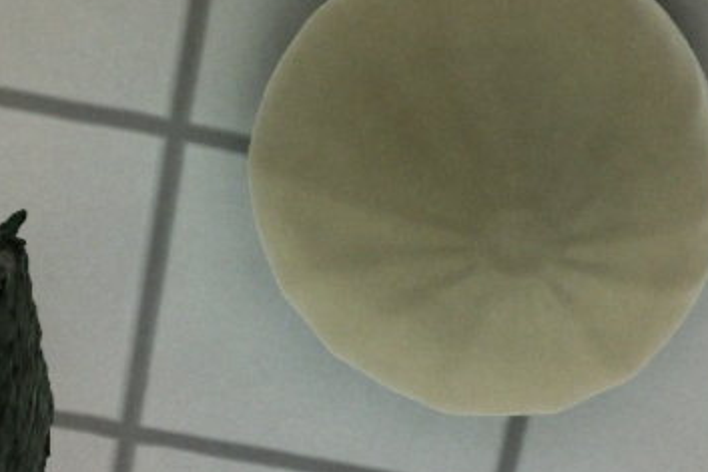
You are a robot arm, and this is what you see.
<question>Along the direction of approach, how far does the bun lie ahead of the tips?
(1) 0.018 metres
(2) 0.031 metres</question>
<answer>(1)</answer>
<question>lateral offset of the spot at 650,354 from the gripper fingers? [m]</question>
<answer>Right: 0.018 metres</answer>
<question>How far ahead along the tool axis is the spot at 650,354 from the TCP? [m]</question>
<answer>0.020 metres</answer>
